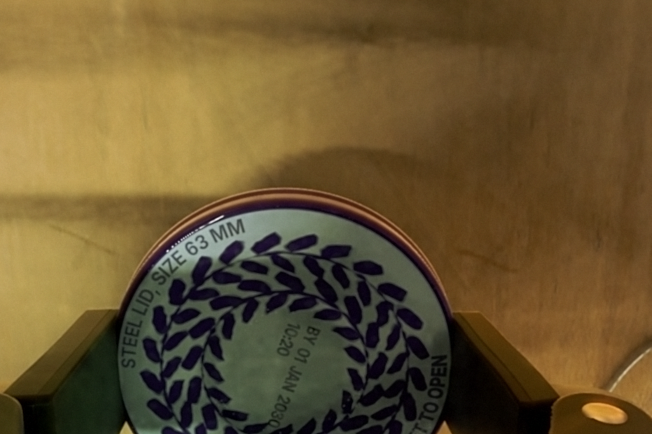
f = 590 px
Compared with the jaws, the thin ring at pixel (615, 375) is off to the right.
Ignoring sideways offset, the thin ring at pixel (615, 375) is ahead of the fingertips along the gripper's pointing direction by 40 mm.
